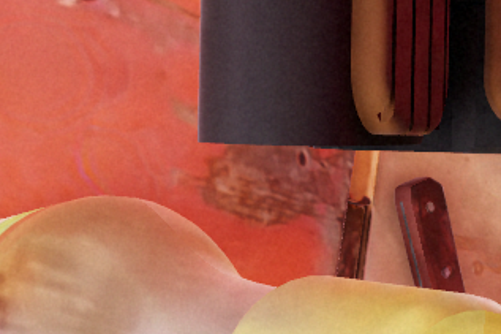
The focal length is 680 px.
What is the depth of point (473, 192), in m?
0.445
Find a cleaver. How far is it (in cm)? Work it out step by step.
Location: (433, 250)
Endpoints: (404, 243), (453, 233)
Apparent span = √((453 − 404)² + (243 − 233)²) = 50 px
True span ≈ 3.1 cm
Depth = focal length × true span ÷ apparent span = 680 × 3.1 ÷ 50 = 42.2 cm
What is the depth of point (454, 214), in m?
0.435
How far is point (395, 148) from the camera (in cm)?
6.7
